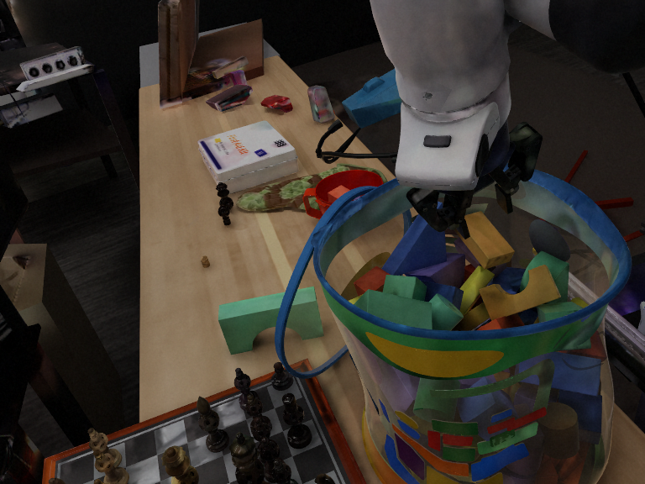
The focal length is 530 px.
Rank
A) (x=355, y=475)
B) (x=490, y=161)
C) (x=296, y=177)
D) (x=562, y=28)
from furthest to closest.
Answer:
(x=296, y=177)
(x=355, y=475)
(x=490, y=161)
(x=562, y=28)

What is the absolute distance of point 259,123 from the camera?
1462mm

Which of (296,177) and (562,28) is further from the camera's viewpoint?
(296,177)

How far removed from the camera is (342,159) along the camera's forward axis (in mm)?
1347

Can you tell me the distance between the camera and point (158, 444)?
693 millimetres

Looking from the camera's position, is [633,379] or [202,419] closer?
[202,419]

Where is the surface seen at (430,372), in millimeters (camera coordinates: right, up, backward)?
(88, -106, -432)

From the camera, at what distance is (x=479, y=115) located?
40.2 cm

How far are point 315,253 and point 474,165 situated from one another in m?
0.194

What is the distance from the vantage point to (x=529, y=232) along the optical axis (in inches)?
24.80

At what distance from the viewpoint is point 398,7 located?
337 mm

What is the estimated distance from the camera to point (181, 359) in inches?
33.21

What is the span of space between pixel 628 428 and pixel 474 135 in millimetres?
456

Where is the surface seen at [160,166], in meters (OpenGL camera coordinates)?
(-0.452, 0.210, -1.482)

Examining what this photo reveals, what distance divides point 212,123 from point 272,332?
1.034 metres

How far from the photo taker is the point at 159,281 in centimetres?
102.7

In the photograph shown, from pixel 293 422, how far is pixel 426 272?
237mm
